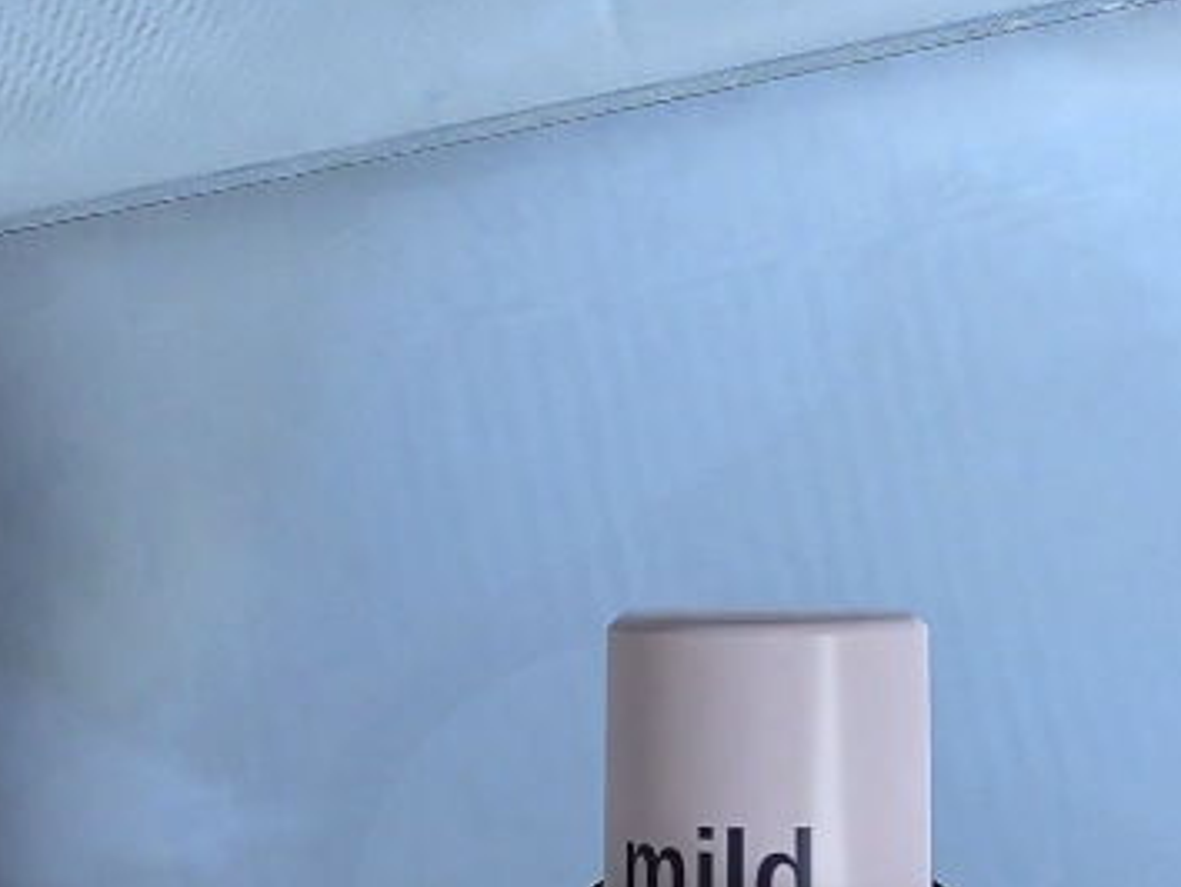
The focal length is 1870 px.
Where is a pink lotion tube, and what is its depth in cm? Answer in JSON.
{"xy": [705, 731], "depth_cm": 10.4}
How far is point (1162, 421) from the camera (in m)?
0.219
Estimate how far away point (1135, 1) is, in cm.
22.9
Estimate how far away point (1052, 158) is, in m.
0.226
